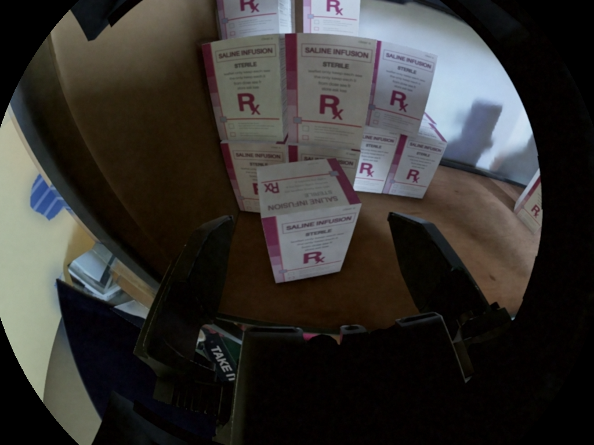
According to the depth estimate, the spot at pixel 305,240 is 178 mm from the camera.
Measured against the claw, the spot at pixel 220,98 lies left.
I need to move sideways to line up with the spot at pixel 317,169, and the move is 9 mm right.
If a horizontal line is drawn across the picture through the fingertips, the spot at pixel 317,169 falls above it.
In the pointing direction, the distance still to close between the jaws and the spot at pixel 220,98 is 131 mm.
